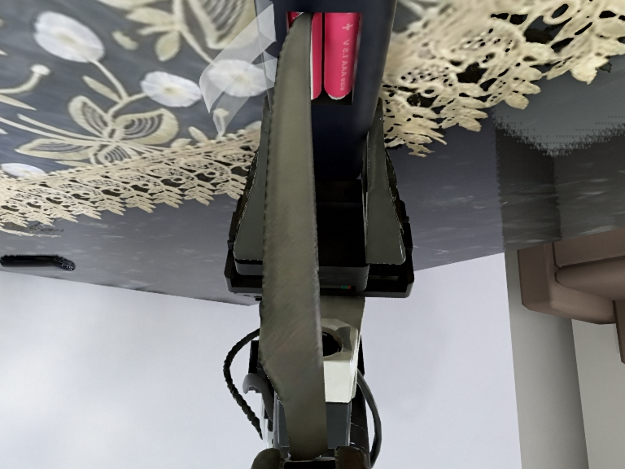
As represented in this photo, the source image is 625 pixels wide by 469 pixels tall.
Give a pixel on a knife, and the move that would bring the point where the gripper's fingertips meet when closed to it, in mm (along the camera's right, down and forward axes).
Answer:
[295,259], offset (-3, -39, 18)

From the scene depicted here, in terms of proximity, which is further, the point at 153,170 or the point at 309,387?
the point at 153,170

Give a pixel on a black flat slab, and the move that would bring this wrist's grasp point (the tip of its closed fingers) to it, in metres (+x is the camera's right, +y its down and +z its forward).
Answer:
[19,266], offset (-0.340, -0.008, 0.476)

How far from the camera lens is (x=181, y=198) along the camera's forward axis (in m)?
0.349

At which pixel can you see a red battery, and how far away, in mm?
[334, 74], 168 mm

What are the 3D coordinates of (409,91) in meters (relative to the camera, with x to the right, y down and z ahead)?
(0.042, -0.062, 0.216)

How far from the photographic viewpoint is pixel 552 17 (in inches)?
6.90

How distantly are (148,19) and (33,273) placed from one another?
22.65 inches

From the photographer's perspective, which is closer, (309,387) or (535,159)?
(309,387)

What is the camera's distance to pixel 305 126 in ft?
0.413

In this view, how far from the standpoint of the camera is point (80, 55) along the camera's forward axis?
0.651 feet

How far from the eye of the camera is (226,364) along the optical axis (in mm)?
622

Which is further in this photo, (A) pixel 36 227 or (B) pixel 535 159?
(A) pixel 36 227

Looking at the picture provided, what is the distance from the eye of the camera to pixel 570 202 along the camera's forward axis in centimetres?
34.1

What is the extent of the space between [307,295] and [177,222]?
326 mm

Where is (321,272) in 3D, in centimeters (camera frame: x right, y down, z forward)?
(0.4, 1.9, 25.0)

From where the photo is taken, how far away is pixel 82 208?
0.376 meters

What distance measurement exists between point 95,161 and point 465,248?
12.68 inches

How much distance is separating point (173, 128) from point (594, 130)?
211 millimetres

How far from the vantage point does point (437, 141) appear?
0.866 ft
